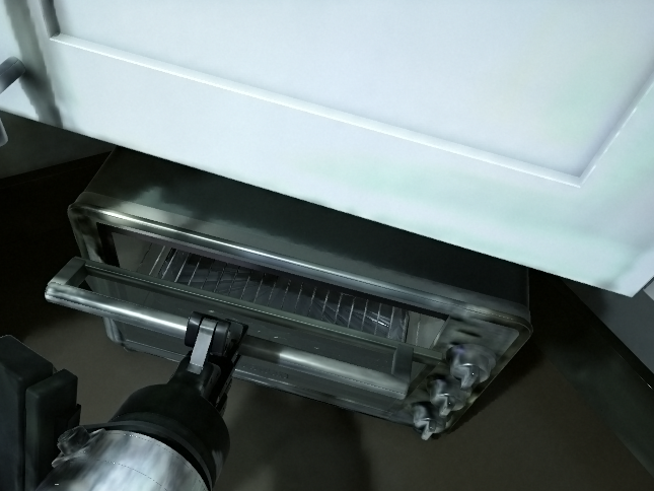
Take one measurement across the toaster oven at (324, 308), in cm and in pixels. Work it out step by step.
Physical span ≈ 43.6 cm
Opposite edges: (74, 234), (507, 362)
Span in pixels = √((507 − 74)² + (362 − 234)²) = 452 px
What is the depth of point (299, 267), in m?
0.49
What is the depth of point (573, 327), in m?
0.73
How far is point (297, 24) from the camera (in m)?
0.23
